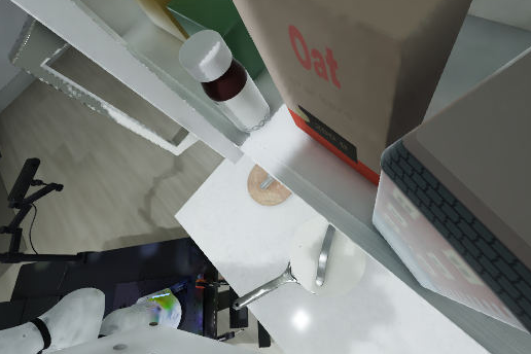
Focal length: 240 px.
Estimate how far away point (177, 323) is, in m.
0.913
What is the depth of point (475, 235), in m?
0.065
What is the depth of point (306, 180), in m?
0.259
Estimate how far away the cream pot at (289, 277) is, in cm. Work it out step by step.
Physical span ≈ 17.5 cm
Opposite edges: (232, 304), (292, 275)
Span in the image = √((292 - 232)² + (304 - 275)²) = 67 px
Distance from the camera = focal length × physical span / span in the image = 240 × 17.5 / 67 = 62.7 cm
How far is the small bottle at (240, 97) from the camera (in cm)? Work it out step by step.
Physical span ≈ 4.5 cm
Opposite edges: (222, 110), (256, 86)
Span in the image = √((256 - 222)² + (110 - 86)²) = 42 px
Distance from the camera = focal length × physical span / span in the image = 240 × 4.5 / 42 = 25.7 cm
